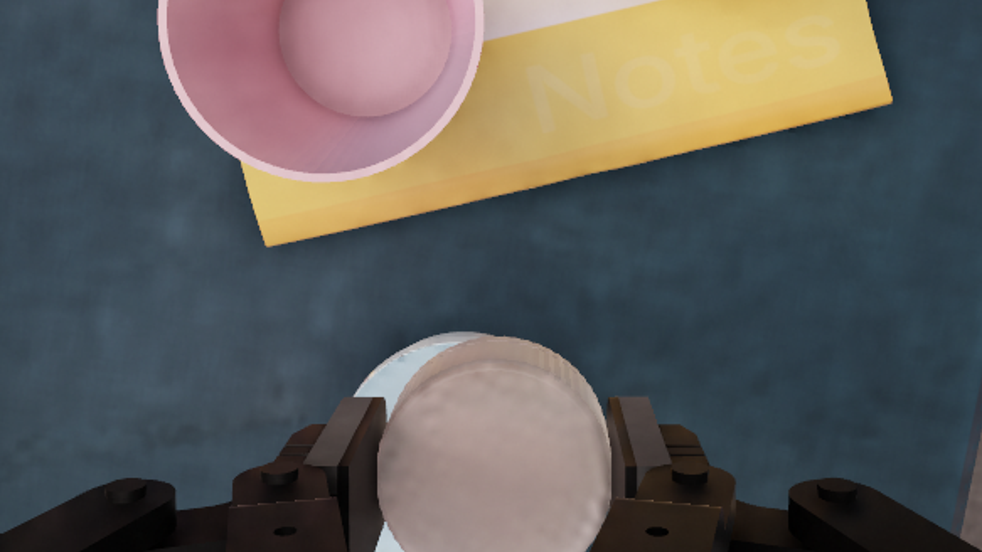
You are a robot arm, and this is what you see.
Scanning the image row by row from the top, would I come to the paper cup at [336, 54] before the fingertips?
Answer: yes
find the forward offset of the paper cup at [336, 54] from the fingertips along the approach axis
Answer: approx. 17.0cm
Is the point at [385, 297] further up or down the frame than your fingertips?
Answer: up
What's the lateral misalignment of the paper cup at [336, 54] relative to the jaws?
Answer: 5.6cm left
